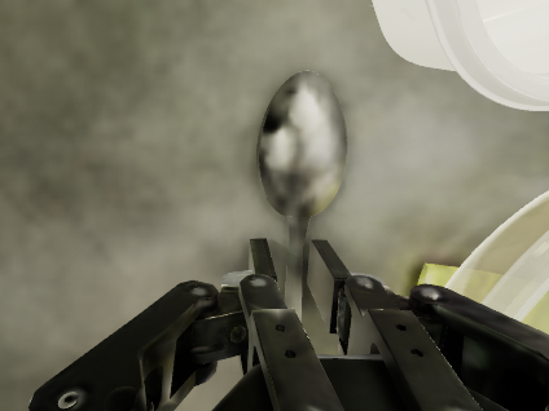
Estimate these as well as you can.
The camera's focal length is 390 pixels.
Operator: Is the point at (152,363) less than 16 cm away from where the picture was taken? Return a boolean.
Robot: True
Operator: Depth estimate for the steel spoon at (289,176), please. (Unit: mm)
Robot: 154 mm or so.
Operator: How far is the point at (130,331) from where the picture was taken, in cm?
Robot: It's roughly 9.5 cm from the lens.
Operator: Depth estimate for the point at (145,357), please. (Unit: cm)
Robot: 9.0 cm.
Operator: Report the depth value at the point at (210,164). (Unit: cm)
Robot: Around 15.8 cm.
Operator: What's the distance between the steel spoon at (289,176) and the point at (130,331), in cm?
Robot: ~8.4 cm
